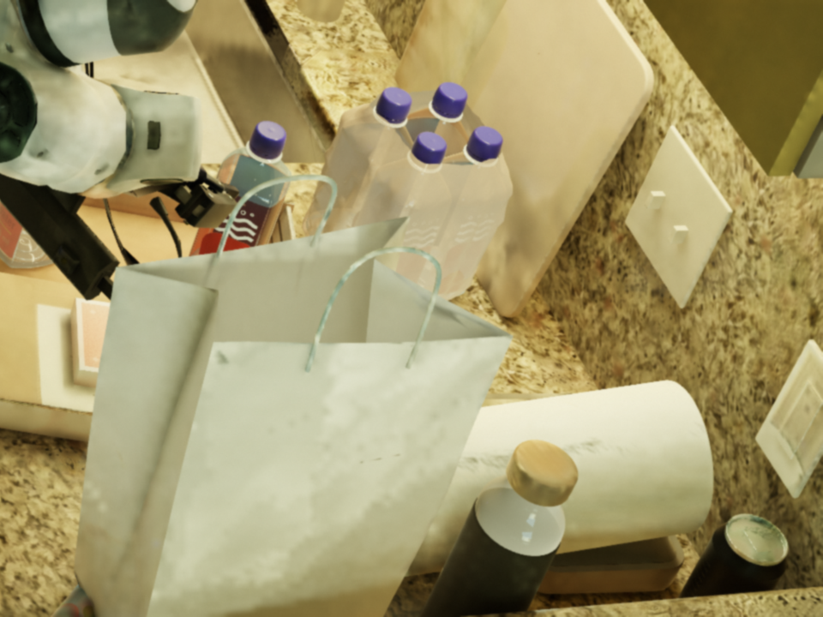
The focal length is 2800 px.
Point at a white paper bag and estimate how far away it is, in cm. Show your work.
Pixel: (217, 395)
Edges: (96, 380), (470, 431)
Span in the image = √((470 − 96)² + (431 − 380)²) = 377 px
Physical span ≈ 27.4 cm
Distance from the camera = focal length × physical span / span in the image = 2800 × 27.4 / 377 = 203.5 cm
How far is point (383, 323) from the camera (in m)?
2.019
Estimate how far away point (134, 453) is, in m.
2.063
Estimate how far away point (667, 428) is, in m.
2.306
